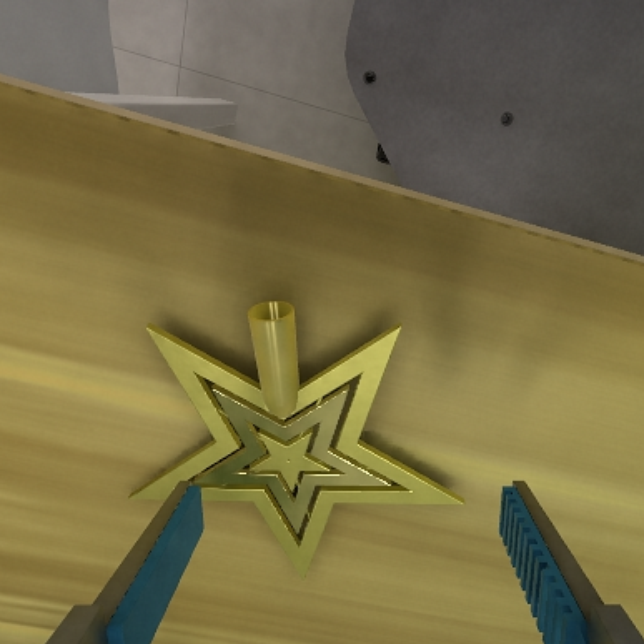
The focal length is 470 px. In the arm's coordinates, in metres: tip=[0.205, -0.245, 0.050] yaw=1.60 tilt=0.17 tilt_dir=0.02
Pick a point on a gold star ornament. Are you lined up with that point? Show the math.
Gold star ornament: at (273, 393)
Where the gripper would land: (354, 422)
Offset right in the image ~ -0.029 m
Offset up in the image ~ 0.017 m
Image right, in the arm's axes = (cos(yaw), sin(yaw)) = (cos(1.60), sin(1.60)) = (-0.029, 1.000)
Image up, in the arm's axes = (-sin(yaw), cos(yaw)) = (-1.000, -0.029)
Move = offset right * image right + offset up * image up = -0.029 * (-0.029, 1.000) + 0.017 * (-1.000, -0.029) = (-0.016, -0.029) m
New position = tip + move = (0.205, -0.245) + (-0.016, -0.029) = (0.189, -0.274) m
Length of the move = sqrt((-0.016)**2 + (-0.029)**2) = 0.033 m
Lined up (within 0.02 m)? 0.033 >= 0.02, so no
